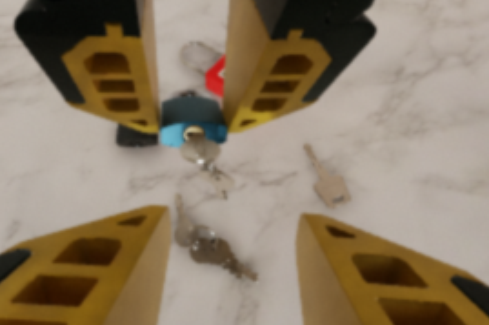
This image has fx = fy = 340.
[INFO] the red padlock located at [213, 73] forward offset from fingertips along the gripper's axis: 19 cm
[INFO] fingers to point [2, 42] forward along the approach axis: 23 cm
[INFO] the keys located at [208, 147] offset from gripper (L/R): Left: 1 cm
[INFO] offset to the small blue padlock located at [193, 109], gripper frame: Left: 2 cm, then up: 1 cm, then forward: 4 cm
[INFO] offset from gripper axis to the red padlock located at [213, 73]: Left: 2 cm, then down: 3 cm
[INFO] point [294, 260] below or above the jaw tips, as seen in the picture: Below
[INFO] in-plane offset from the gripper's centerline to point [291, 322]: Right: 4 cm, then down: 13 cm
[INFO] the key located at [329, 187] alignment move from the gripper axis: Right: 7 cm, then down: 9 cm
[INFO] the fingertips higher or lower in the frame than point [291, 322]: Higher
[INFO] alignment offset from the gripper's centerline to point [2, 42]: Left: 23 cm, then down: 2 cm
